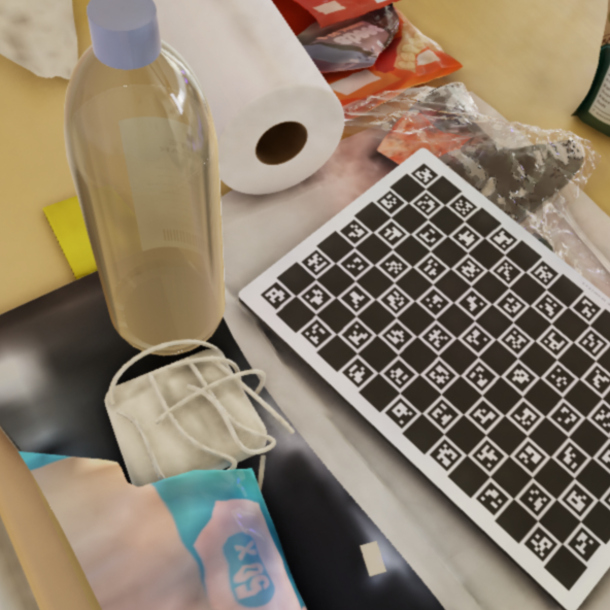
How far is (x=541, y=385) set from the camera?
547 millimetres

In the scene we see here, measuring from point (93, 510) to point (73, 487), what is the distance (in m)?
0.019

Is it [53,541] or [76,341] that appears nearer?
[53,541]

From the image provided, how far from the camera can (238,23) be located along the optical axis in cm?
60.2

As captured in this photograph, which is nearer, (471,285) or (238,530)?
(238,530)

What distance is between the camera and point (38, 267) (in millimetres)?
606

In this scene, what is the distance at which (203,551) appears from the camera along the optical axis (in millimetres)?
441

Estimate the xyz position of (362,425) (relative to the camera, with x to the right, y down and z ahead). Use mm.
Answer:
(39, 81, 538)

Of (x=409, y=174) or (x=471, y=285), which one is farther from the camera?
(x=409, y=174)

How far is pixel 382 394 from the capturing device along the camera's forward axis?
1.760 feet

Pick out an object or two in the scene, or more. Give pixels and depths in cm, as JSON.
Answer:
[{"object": "clear plastic bag", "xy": [482, 159], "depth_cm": 63.1}, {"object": "clear plastic bottle", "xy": [169, 251], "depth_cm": 45.0}]

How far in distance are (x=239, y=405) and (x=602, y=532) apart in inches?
9.65

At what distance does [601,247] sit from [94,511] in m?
0.445

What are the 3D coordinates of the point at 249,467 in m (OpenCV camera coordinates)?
(-0.035, 0.103, 0.511)

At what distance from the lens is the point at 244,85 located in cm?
57.1

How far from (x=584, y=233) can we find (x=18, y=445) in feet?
1.518

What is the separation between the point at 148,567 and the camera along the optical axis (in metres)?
0.434

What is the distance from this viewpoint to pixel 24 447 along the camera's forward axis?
20.02 inches
